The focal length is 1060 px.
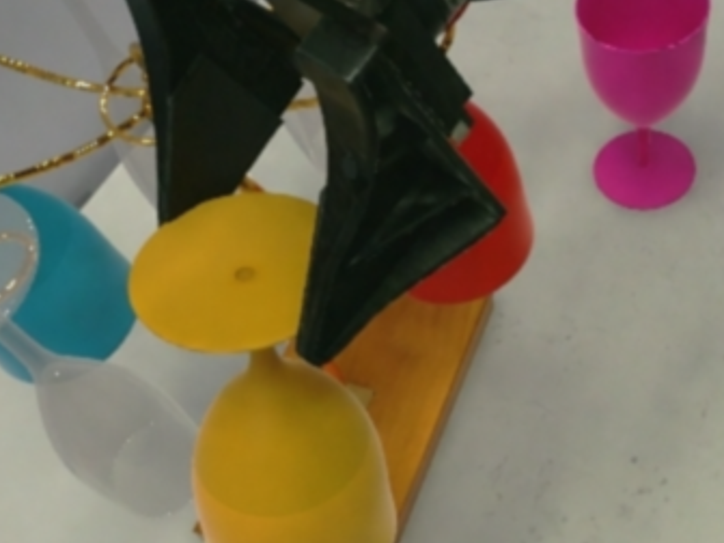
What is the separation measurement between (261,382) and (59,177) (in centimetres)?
50.7

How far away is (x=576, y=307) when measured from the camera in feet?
2.360

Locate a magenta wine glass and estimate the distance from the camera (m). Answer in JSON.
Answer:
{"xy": [634, 65], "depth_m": 0.624}

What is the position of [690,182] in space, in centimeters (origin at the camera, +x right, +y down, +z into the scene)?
(23.9, -6.5, 75.1)

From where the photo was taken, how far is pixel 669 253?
725mm

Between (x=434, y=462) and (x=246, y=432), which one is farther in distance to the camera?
(x=434, y=462)

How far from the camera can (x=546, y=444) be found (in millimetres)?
670

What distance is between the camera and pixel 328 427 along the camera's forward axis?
1.353ft

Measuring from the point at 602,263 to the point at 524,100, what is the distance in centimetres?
16.9

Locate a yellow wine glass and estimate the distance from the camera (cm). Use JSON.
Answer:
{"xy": [285, 434], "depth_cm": 40.4}

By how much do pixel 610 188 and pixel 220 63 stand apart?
1.495 feet

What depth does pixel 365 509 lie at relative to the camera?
43.2 centimetres

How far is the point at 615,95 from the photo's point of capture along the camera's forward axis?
2.153ft

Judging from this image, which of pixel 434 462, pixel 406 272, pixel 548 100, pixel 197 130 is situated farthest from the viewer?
pixel 548 100

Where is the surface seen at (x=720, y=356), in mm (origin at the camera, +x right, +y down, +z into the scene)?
(234, 56, 674)

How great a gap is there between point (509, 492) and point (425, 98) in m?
0.425

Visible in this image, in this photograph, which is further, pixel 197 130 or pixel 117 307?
pixel 117 307

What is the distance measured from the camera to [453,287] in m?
0.517

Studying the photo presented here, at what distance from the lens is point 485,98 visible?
2.762ft
